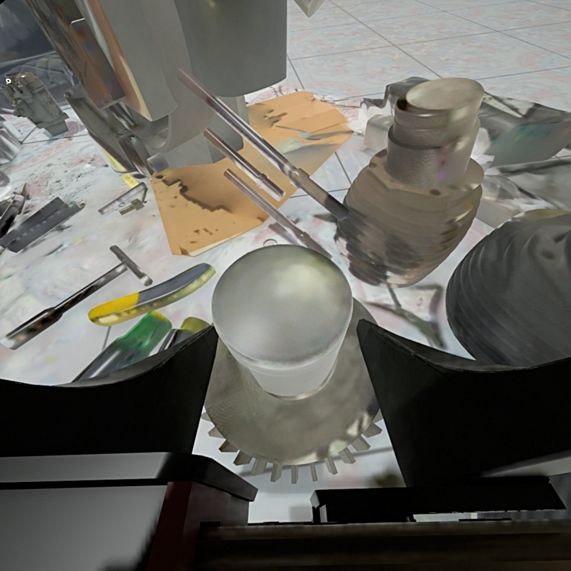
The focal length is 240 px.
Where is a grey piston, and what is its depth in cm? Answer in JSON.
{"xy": [301, 295], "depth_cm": 9.7}
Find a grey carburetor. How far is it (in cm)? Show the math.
Pixel: (48, 111)
Opposite edges: (18, 117), (50, 93)
Span in the image = sqrt((50 - 18)^2 + (117 - 93)^2) = 40 px
Physical span: about 7.1 cm
Distance = focal length * physical span / span in the image = 240 * 7.1 / 40 = 42.6 cm
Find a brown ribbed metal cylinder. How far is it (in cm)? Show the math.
Pixel: (406, 195)
Opposite edges: (374, 154), (477, 209)
Span in the image = sqrt((477 - 374)^2 + (209 - 154)^2) = 117 px
Physical span: about 10.5 cm
Distance = focal length * physical span / span in the image = 240 * 10.5 / 117 = 21.5 cm
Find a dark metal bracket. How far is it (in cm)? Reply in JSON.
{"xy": [42, 222], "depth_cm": 32.1}
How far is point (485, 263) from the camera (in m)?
0.180
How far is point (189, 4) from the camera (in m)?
0.175
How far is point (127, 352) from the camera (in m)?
0.196
